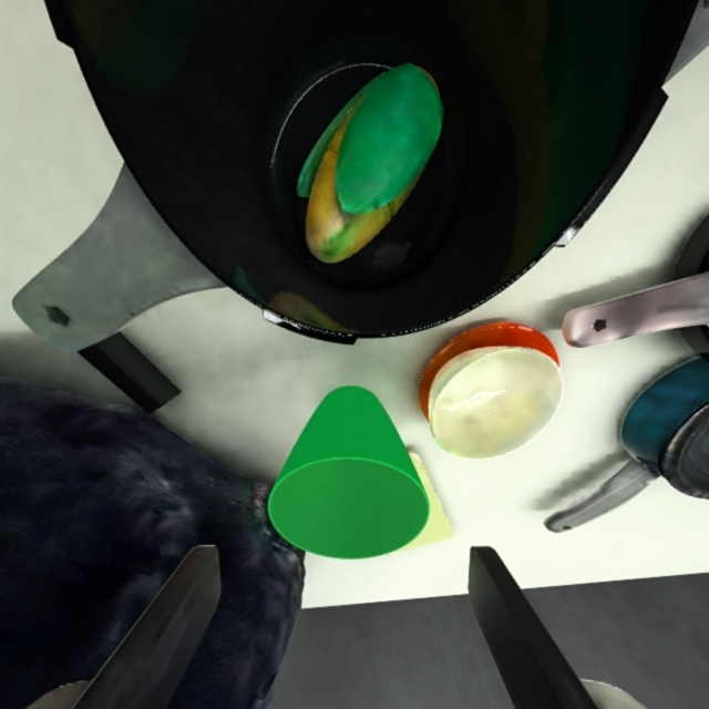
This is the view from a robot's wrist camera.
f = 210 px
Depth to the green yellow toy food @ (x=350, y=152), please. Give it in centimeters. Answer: 7.6 cm
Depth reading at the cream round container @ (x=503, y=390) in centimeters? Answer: 15.7 cm
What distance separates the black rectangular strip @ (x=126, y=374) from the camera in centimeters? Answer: 14.0 cm
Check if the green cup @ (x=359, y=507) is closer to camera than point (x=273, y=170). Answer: no
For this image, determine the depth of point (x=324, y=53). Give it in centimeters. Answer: 9.1 cm
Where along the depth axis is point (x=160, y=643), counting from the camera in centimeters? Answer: 4.9 cm
